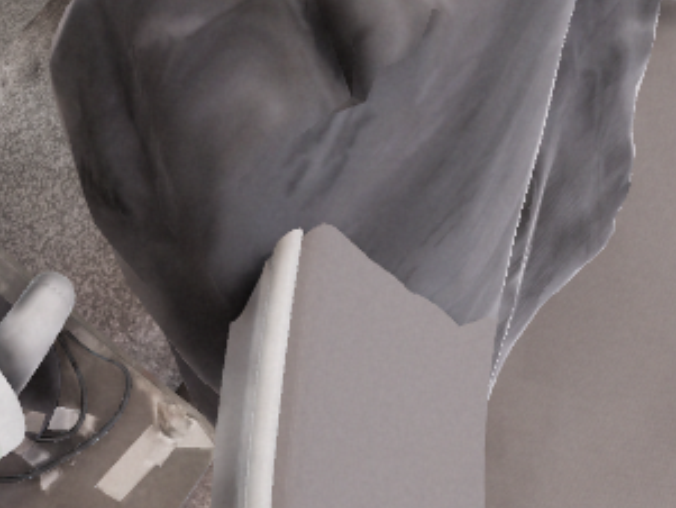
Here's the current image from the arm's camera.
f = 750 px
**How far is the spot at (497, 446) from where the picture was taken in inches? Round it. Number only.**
20

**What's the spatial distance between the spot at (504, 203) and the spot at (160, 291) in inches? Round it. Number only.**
3

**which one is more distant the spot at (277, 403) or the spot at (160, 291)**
spot at (160, 291)

